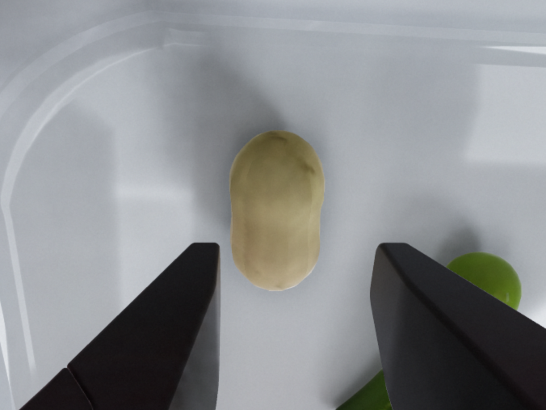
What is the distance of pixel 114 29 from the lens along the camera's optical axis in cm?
9.1

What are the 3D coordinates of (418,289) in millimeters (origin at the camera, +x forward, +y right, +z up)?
(67, 17, -10)

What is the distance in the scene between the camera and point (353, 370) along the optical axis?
13.2 cm

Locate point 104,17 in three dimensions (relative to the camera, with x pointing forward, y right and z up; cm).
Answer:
(8.8, -2.7, 3.0)

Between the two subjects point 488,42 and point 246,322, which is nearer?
point 488,42

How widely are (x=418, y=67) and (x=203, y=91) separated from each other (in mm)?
38

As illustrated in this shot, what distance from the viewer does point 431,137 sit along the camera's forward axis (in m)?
0.107

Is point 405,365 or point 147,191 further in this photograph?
point 147,191

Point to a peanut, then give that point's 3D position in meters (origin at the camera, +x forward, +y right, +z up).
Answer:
(274,170), at (0.090, 0.000, 0.006)

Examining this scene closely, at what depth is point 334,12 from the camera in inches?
3.59

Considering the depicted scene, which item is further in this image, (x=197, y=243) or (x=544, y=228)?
(x=544, y=228)

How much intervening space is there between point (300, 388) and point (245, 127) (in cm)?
6.7

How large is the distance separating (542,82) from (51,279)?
4.01 inches

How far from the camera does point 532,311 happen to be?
128 millimetres

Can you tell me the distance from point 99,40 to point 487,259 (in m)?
0.081

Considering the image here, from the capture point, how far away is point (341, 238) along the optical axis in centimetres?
11.5

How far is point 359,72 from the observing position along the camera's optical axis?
0.100 meters

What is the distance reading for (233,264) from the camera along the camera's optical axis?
0.380ft
